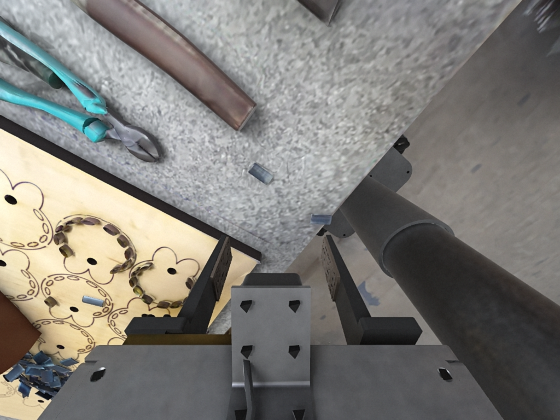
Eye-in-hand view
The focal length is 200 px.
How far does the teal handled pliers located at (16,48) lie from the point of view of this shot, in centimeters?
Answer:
The teal handled pliers located at (16,48) sits about 15.4 centimeters away.
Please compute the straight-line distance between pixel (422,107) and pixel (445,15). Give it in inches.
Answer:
Looks like 2.6 inches.
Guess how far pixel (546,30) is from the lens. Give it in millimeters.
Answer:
That's 935 millimeters.
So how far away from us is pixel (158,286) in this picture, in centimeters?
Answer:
I'd estimate 24.7 centimeters.
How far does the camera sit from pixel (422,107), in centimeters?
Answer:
Approximately 18.4 centimeters.
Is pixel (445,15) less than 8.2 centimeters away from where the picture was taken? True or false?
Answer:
false
